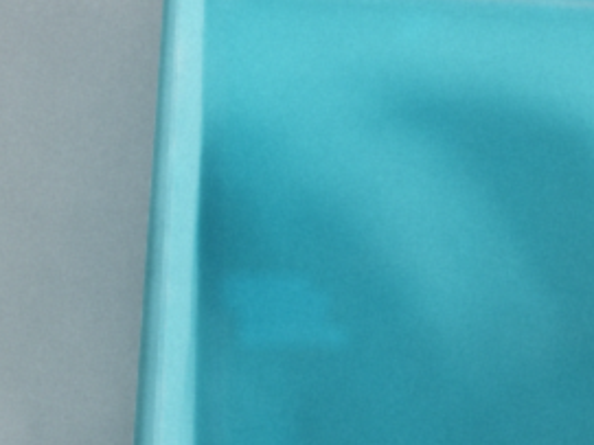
What's the distance from my viewpoint to the surface at (487,235)? Measure in centimetres. Answer in JSON. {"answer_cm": 21.7}
What distance is there between the surface at (496,25) and the surface at (487,235)? Measure in centimetres. Answer in JSON. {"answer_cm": 9.7}
Pick the nearer of the surface at (485,215) and the surface at (496,25). Answer in JSON. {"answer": "surface at (485,215)"}
What's the straight distance from the surface at (340,329) over to the surface at (292,268)? Measure in centimetres. Answer in JSON. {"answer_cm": 2.3}
How far is the surface at (364,329) from where the picture was taken? Measure in centimetres. Answer in JSON. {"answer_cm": 19.6}
9 cm: is the surface at (340,329) farther than that from the camera? Answer in JSON. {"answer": true}
Guess how far the surface at (292,268) is from the lens. Measure in centimetres. Answer in JSON. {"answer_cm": 19.9}
